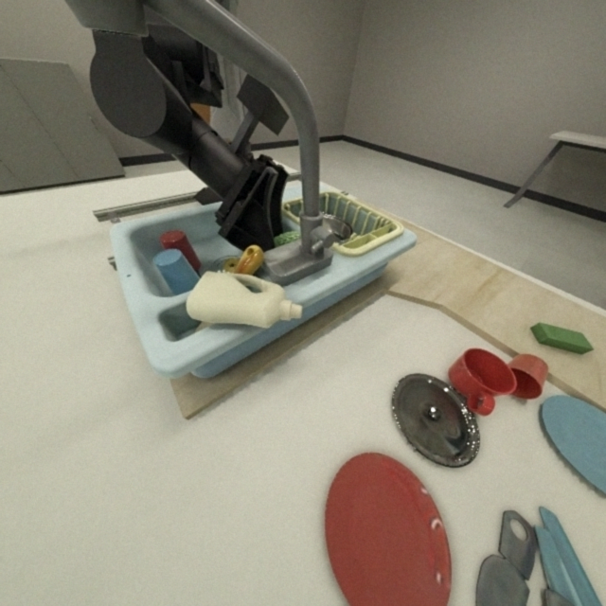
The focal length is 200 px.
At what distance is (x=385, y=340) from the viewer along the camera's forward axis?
30.5 cm

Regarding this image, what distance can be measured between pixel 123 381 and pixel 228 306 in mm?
194

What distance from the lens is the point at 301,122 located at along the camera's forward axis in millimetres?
159

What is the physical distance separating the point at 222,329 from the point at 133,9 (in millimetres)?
184

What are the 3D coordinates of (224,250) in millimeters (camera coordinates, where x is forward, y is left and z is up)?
(363, 142, 95)

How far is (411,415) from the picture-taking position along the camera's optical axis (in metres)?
0.237

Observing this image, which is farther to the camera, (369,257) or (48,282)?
(48,282)

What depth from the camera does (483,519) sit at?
0.608ft

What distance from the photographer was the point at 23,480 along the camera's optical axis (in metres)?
0.182

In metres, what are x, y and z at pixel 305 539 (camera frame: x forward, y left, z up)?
(0.170, -0.002, -0.201)

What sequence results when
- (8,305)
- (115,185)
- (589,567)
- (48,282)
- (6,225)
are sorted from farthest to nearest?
(115,185) > (6,225) > (48,282) > (8,305) > (589,567)

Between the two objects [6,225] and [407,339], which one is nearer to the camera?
[407,339]

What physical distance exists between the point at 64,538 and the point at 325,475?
0.219 m

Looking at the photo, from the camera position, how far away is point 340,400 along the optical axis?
0.245 meters

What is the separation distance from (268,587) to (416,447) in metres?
0.171

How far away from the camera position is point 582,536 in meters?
0.182

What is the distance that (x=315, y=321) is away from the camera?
30.5 cm
